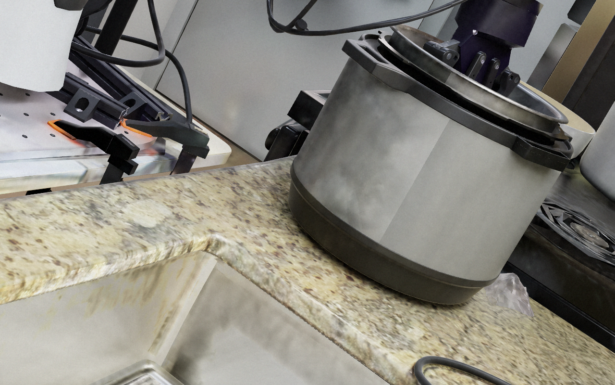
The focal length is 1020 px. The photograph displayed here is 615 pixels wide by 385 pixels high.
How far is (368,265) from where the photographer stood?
37.19 inches

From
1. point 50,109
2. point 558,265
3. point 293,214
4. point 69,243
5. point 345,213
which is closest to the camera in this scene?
point 69,243

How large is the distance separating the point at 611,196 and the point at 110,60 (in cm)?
84.9

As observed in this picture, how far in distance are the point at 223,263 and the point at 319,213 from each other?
0.363 feet

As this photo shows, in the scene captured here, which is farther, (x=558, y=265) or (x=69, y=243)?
(x=558, y=265)

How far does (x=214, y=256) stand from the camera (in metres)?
0.903

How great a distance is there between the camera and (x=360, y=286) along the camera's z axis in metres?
0.950

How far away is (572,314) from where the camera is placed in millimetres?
1169

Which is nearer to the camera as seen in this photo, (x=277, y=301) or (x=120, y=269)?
(x=120, y=269)

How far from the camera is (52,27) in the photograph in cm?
98.7

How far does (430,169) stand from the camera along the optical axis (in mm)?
904

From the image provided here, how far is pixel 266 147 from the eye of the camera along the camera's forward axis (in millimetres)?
1325

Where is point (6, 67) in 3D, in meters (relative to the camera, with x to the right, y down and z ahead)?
(-0.288, -0.119, 0.976)

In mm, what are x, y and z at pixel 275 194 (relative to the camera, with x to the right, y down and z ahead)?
(-33, 2, 1065)

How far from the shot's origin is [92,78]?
4.027 feet

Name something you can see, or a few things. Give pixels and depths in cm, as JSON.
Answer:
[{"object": "black power cord", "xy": [418, 373], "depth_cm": 82.4}, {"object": "crumpled grey wrap", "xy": [506, 287], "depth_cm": 110.8}]

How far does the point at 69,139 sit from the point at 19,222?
0.309 m

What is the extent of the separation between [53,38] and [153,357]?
32.5 cm
